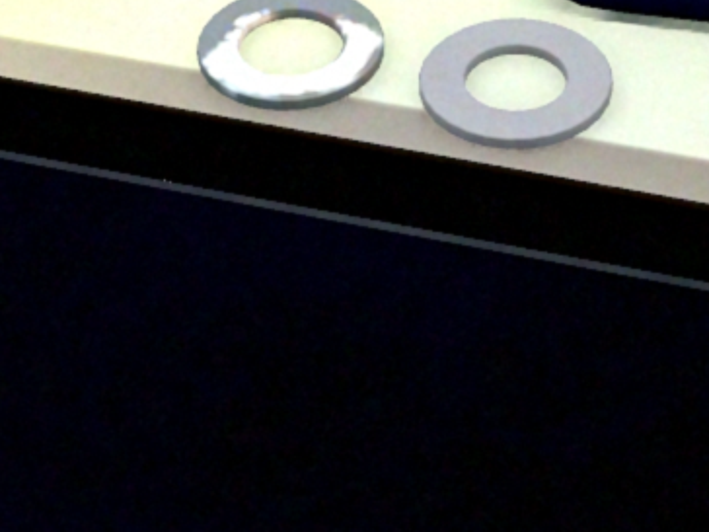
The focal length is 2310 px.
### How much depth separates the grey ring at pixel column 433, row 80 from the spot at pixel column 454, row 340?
0.98 m

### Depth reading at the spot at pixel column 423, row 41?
0.71 m

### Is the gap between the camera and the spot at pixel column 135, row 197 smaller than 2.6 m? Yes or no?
yes

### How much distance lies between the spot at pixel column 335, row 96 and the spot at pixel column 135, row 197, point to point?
1.12 m

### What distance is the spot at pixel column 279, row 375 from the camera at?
1.65 m

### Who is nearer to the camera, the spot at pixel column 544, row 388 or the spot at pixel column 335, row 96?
the spot at pixel column 335, row 96

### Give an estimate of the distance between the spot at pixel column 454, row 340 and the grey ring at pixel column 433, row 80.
0.98 m

